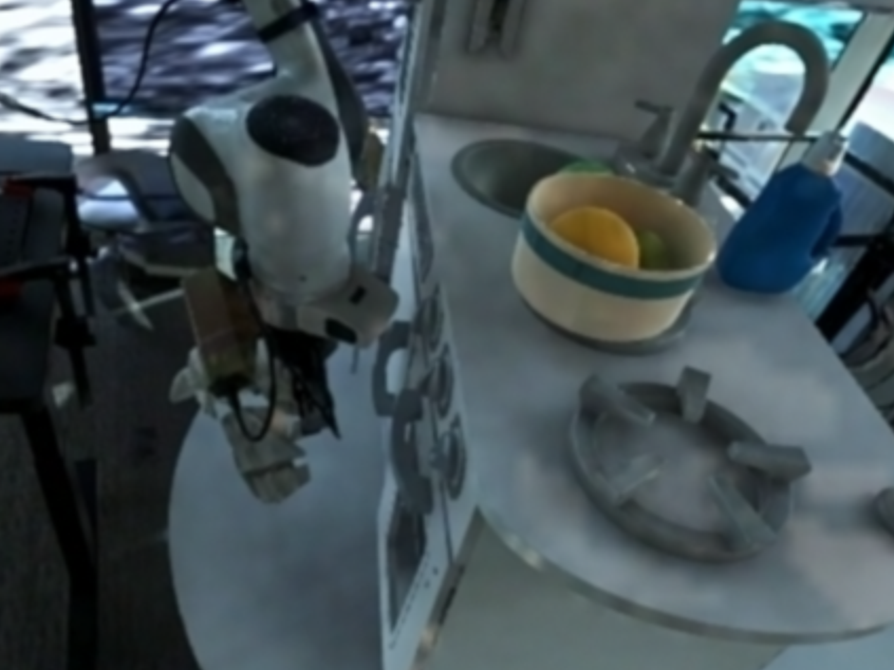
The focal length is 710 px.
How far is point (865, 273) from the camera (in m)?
1.80
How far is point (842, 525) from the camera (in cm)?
41.6
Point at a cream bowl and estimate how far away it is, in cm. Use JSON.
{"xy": [597, 292], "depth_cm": 43.4}
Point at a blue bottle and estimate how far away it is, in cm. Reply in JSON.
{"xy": [791, 199], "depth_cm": 52.6}
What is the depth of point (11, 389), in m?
0.79
